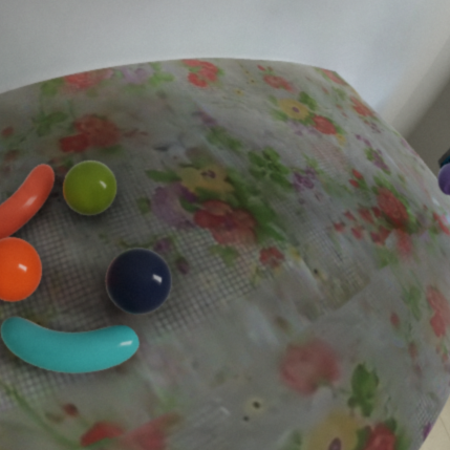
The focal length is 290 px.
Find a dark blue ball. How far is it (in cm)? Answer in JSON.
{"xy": [130, 275], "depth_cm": 12.4}
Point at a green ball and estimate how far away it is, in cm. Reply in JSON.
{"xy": [88, 193], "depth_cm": 14.9}
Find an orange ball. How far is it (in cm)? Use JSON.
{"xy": [4, 264], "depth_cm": 11.3}
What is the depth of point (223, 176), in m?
0.215
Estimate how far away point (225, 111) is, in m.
0.263
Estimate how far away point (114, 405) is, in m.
0.122
